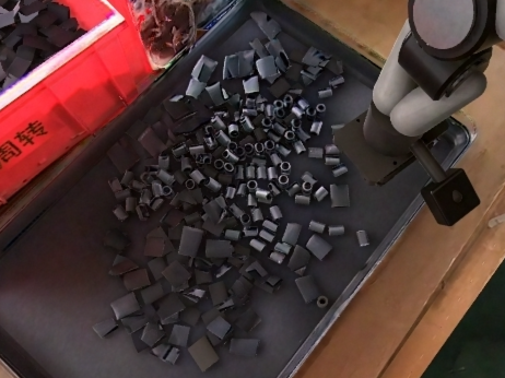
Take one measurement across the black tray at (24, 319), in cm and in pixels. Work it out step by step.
Physical span ~ 40.4 cm
Edges: (104, 127), (319, 342)
Span in the image = sqrt((319 - 104)**2 + (342 - 127)**2) = 304 px
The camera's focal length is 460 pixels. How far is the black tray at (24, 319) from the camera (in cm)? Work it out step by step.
Distance = focal length * physical span / span in the image = 460 * 40.4 / 304 = 61.1 cm
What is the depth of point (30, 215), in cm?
59.6
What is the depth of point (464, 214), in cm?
43.4
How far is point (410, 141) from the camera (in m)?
0.422
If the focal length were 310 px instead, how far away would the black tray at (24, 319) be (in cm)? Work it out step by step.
Distance = focal length * physical span / span in the image = 310 * 40.4 / 304 = 41.2 cm
